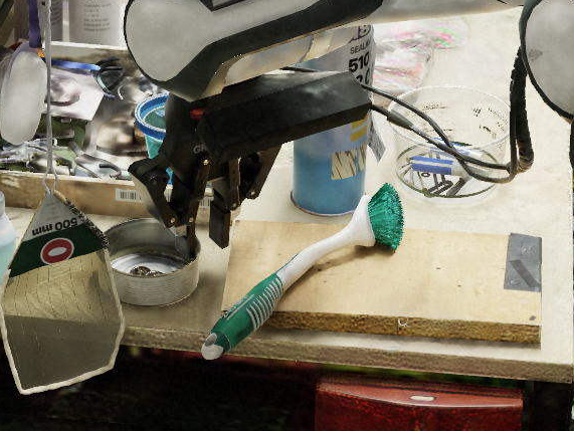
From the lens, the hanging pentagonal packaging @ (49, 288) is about 157 centimetres away.
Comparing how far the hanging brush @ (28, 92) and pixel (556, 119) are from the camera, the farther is pixel (556, 119).
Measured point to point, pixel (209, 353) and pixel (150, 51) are 27 centimetres apart.
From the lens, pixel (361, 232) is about 165 centimetres away.
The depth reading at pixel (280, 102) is 150 centimetres.
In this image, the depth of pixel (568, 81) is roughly 107 centimetres.
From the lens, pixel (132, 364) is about 165 centimetres away.
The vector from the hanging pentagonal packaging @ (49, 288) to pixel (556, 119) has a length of 58 centimetres.
